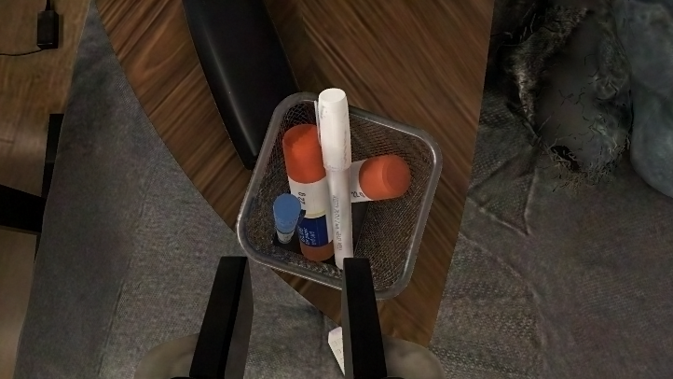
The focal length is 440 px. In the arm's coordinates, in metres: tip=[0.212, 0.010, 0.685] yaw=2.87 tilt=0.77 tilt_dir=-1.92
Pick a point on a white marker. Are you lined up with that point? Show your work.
White marker: at (335, 99)
Where the gripper would land if it went straight down: (283, 284)
Offset right in the picture ≈ 0.022 m
Offset up in the picture ≈ 0.094 m
Picture right, in the arm's axes = (cos(yaw), sin(yaw)) = (cos(2.87), sin(2.87)) = (-0.963, 0.268)
Picture up, in the arm's axes = (-sin(yaw), cos(yaw)) = (-0.268, -0.963)
Move = offset right × picture right + offset up × picture up = 0.022 × (-0.963, 0.268) + 0.094 × (-0.268, -0.963) = (-0.046, -0.085) m
New position = tip + move = (0.212, 0.010) + (-0.046, -0.085) = (0.166, -0.075) m
Distance to move = √((-0.046)² + (-0.085)²) = 0.097 m
Lined up (within 0.02 m)? 0.097 ≥ 0.02, so no
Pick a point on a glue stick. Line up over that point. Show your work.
Glue stick: at (383, 182)
Where the gripper would land if it went straight down: (283, 284)
Offset right in the picture ≈ 0.055 m
Offset up in the picture ≈ 0.059 m
Picture right, in the arm's axes = (cos(yaw), sin(yaw)) = (cos(2.87), sin(2.87)) = (-0.963, 0.268)
Picture up, in the arm's axes = (-sin(yaw), cos(yaw)) = (-0.268, -0.963)
Move = offset right × picture right + offset up × picture up = 0.055 × (-0.963, 0.268) + 0.059 × (-0.268, -0.963) = (-0.069, -0.042) m
New position = tip + move = (0.212, 0.010) + (-0.069, -0.042) = (0.143, -0.032) m
Distance to move = √((-0.069)² + (-0.042)²) = 0.081 m
Already lined up (within 0.02 m)? 0.081 ≥ 0.02, so no
